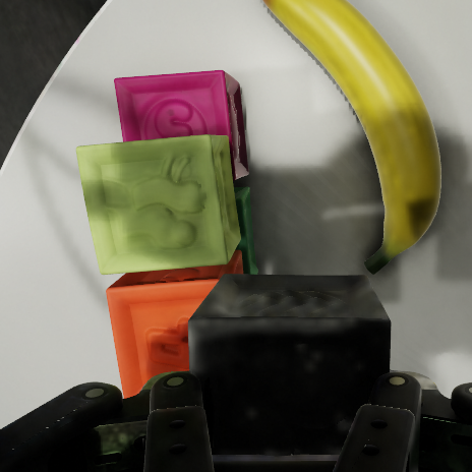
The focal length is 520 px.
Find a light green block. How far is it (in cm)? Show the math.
Pixel: (172, 221)
Edge pixels: (153, 139), (165, 269)
Size in pixels = sqrt((165 - 153)**2 + (269 - 139)**2) = 131 px
True size ~ 5.3 cm
Distance = focal length * true size / size in pixels = 520 * 5.3 / 131 = 21.0 cm
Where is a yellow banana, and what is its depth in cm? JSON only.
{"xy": [397, 156], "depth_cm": 28.1}
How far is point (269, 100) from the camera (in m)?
0.31
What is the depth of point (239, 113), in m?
0.30
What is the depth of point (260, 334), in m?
0.14
